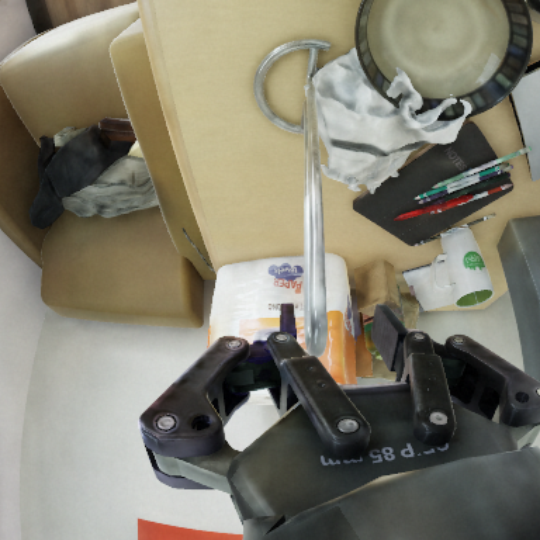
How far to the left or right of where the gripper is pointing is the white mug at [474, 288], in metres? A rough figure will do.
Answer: right 0.31 metres
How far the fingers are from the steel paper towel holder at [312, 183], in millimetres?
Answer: roughly 101 millimetres
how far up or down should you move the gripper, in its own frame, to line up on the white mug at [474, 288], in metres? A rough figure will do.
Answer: down 0.10 metres
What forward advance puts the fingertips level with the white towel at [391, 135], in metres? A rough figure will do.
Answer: roughly 0.19 metres
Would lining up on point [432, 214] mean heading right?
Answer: yes
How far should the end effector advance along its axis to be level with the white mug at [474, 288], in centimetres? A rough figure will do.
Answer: roughly 29 centimetres
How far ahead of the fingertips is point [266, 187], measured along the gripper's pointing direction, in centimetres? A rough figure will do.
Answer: roughly 35 centimetres
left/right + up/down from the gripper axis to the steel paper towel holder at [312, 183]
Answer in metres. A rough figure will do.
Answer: left 0.01 metres, up 0.07 metres
